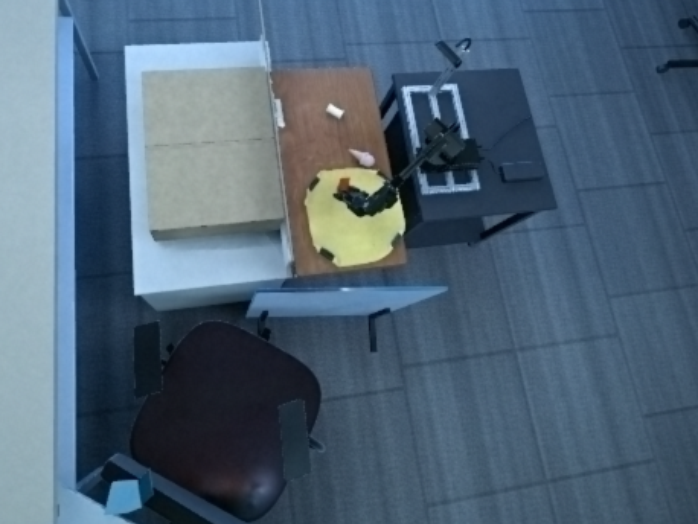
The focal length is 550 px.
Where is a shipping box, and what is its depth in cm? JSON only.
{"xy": [230, 188], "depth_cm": 158.7}
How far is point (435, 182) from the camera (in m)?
1.782
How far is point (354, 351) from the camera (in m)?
2.205
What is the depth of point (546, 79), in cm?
277.8
